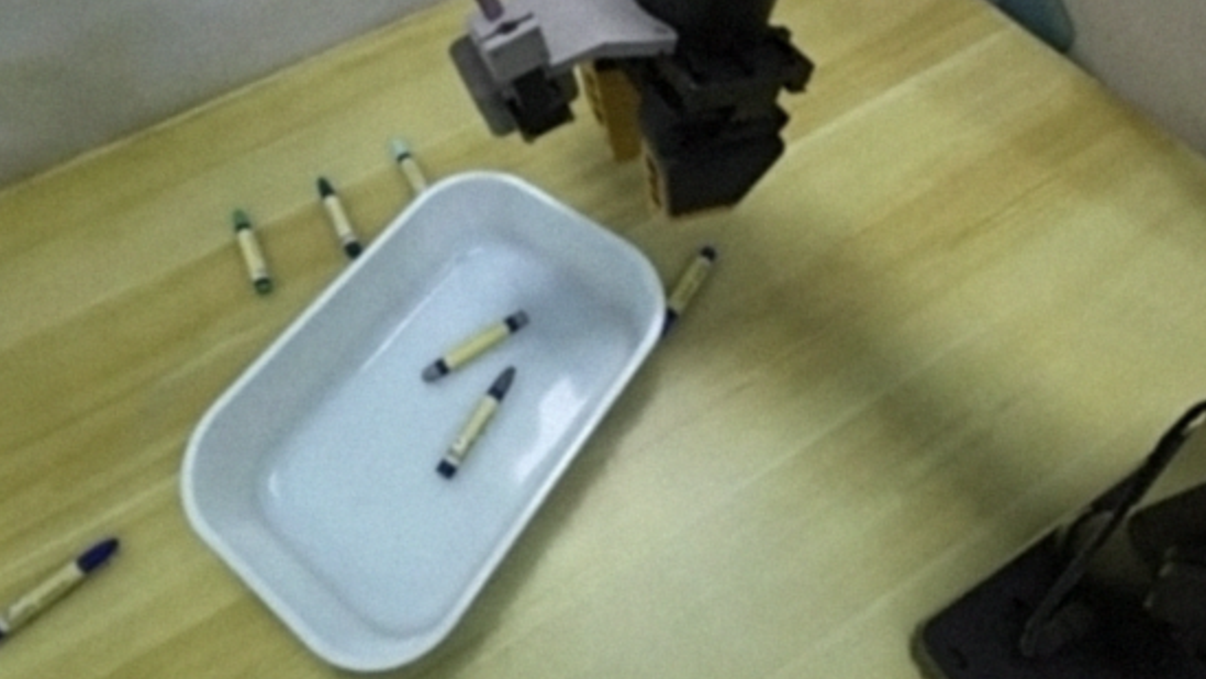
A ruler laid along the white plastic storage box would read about 9.7 inches.
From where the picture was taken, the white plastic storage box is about 14.7 inches away.
